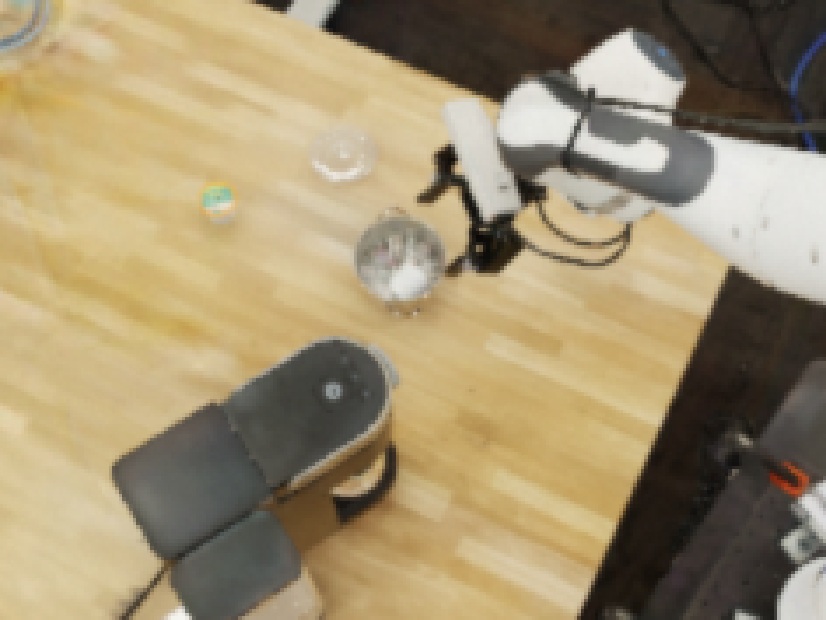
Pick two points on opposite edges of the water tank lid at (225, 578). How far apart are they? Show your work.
Actual size ≈ 11.8 cm
Opposite edges: (185, 605), (289, 536)
Size in pixels = sqrt((289 - 185)^2 + (605 - 536)^2) = 125 px
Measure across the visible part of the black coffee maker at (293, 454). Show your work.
Actual size ≈ 28.1 cm
Opposite edges: (148, 542), (391, 396)
Size in pixels = sqrt((391 - 148)^2 + (542 - 396)^2) = 283 px
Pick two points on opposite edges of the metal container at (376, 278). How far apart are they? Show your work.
Actual size ≈ 12.6 cm
Opposite edges: (366, 227), (433, 295)
Size in pixels = sqrt((433 - 366)^2 + (295 - 227)^2) = 95 px
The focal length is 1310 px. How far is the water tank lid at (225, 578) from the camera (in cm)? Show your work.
Depth = focal length * actual size / size in pixels = 1310 * 11.8 / 125 = 123.7 cm
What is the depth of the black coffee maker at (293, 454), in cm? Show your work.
Depth = focal length * actual size / size in pixels = 1310 * 28.1 / 283 = 130.1 cm
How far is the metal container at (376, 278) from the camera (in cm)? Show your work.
Depth = focal length * actual size / size in pixels = 1310 * 12.6 / 95 = 173.7 cm
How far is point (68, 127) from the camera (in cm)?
183.5
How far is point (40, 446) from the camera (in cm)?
164.5
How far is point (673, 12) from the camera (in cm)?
279.1
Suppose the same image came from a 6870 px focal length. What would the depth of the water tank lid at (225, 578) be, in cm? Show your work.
Depth = focal length * actual size / size in pixels = 6870 * 11.8 / 125 = 648.5 cm
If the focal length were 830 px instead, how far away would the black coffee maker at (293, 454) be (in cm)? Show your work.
Depth = focal length * actual size / size in pixels = 830 * 28.1 / 283 = 82.4 cm
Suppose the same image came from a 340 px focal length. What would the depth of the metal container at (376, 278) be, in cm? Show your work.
Depth = focal length * actual size / size in pixels = 340 * 12.6 / 95 = 45.1 cm
